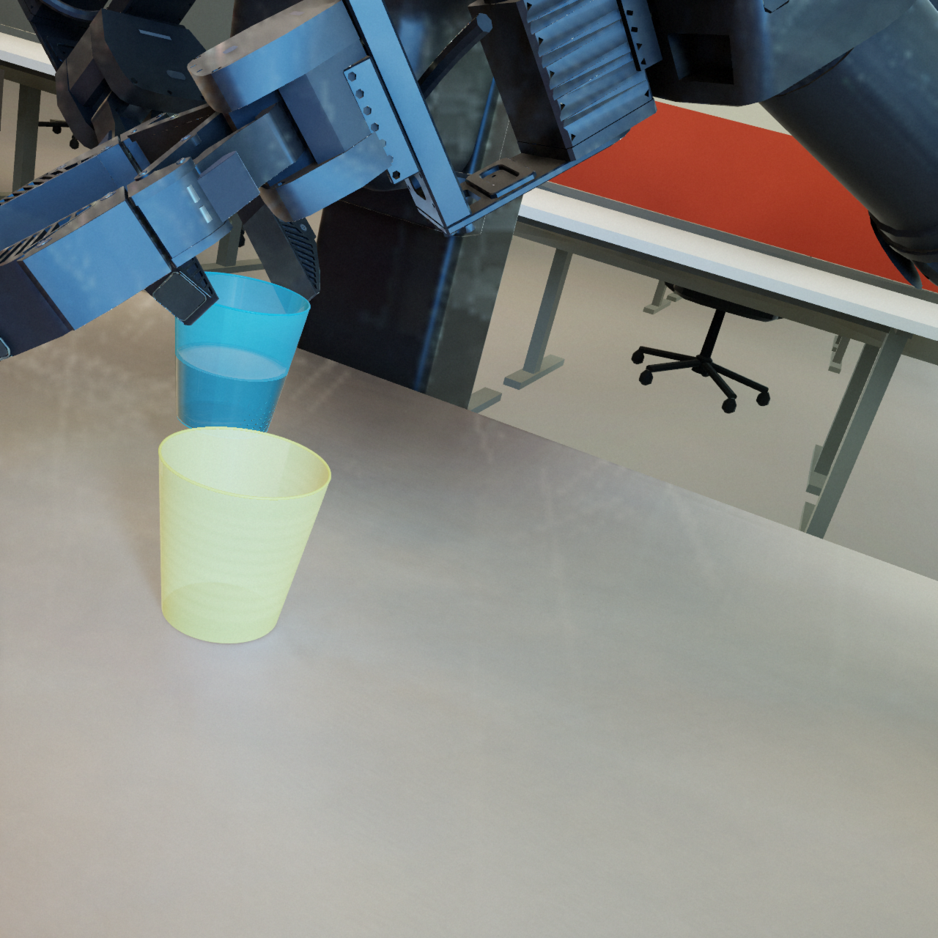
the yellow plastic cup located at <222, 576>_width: 6.5 cm
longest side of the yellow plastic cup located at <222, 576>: 10.3 cm
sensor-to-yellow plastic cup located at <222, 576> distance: 41.6 cm
